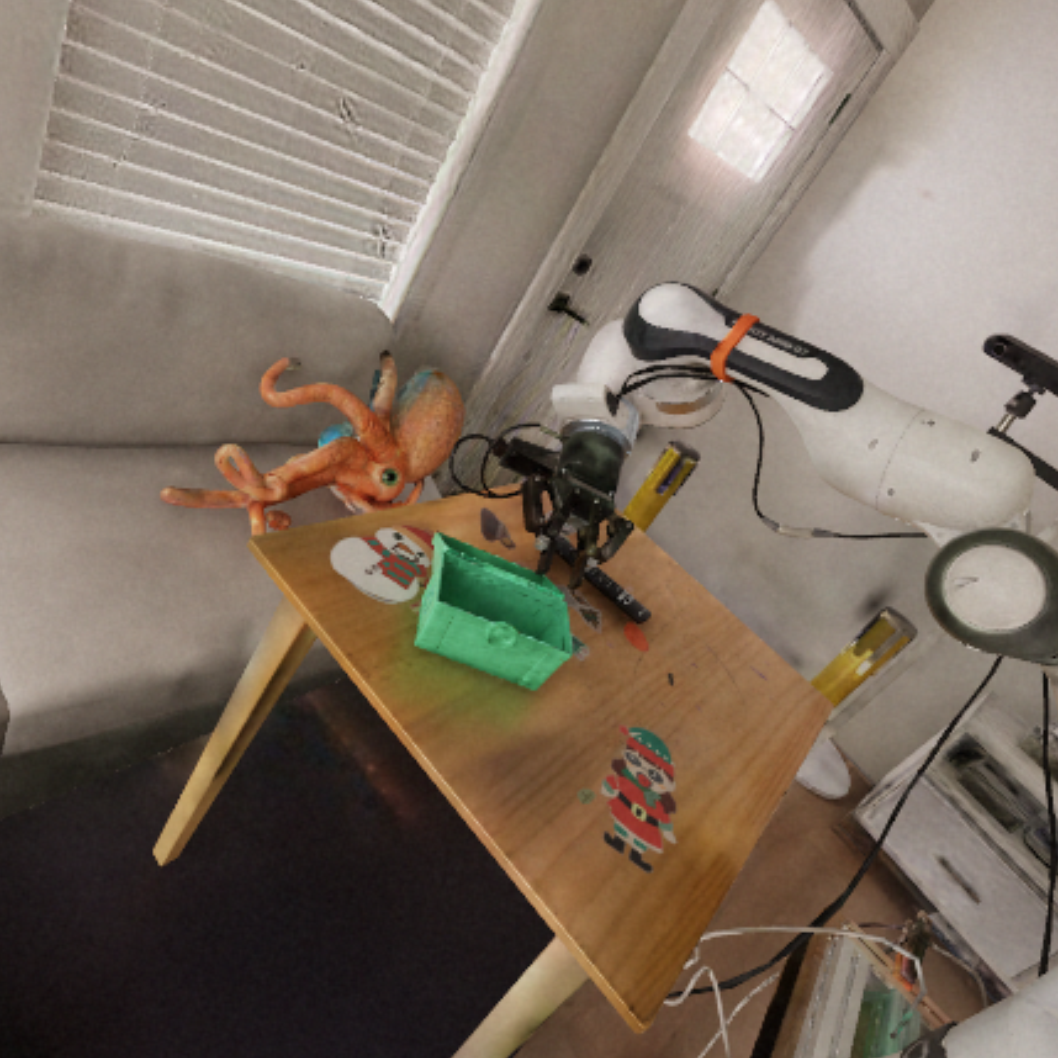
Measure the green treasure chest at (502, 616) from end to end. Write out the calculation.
Physical size ≈ 14.6 cm
Endpoints: (427, 588), (572, 643)
Apparent size = √((572 − 427)² + (643 − 588)²) = 155 px
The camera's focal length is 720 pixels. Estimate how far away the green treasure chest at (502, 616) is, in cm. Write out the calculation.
Distance from the camera = focal length × physical size / apparent size = 720 × 14.6 / 155 = 67.8 cm
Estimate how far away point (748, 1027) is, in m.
1.650
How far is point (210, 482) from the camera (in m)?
1.498
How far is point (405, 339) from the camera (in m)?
2.060
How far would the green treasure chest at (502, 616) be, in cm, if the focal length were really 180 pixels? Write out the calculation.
Distance from the camera = focal length × physical size / apparent size = 180 × 14.6 / 155 = 17.0 cm
